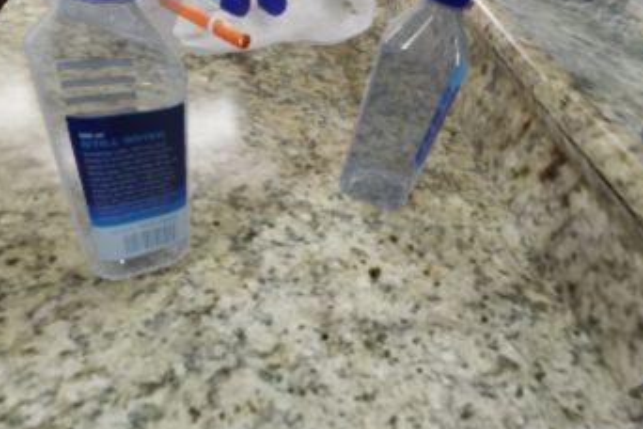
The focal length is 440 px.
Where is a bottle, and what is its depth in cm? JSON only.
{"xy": [427, 76], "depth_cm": 28.2}
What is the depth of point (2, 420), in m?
0.205
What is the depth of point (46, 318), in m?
0.242
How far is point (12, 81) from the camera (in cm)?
36.8
